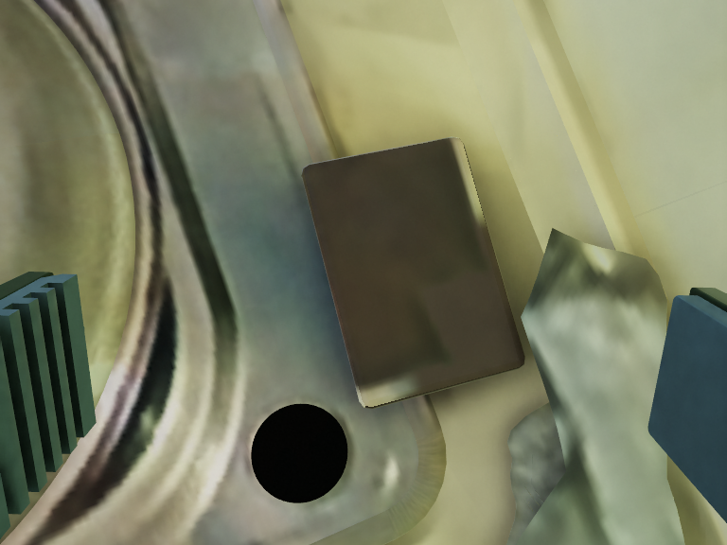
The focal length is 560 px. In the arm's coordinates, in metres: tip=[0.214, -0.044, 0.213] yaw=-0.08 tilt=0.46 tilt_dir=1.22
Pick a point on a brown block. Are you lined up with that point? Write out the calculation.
Brown block: pixel (385, 252)
Going straight down, the gripper lands at: (313, 353)
Offset right in the image ≈ 0.026 m
Offset up in the image ≈ 0.040 m
Image right, in the arm's axes = (cos(yaw), sin(yaw)) = (cos(-0.08), sin(-0.08)) = (0.997, -0.080)
Image up, in the arm's axes = (-sin(yaw), cos(yaw)) = (0.080, 0.997)
Move = offset right × image right + offset up × image up = 0.026 × (0.997, -0.080) + 0.040 × (0.080, 0.997) = (0.029, 0.038) m
Goal = tip + move = (0.214, -0.044) + (0.029, 0.038) = (0.243, -0.006) m
Distance to move = √(0.029² + 0.038²) = 0.048 m
Lined up (within 0.02 m)? 0.048 ≥ 0.02, so no
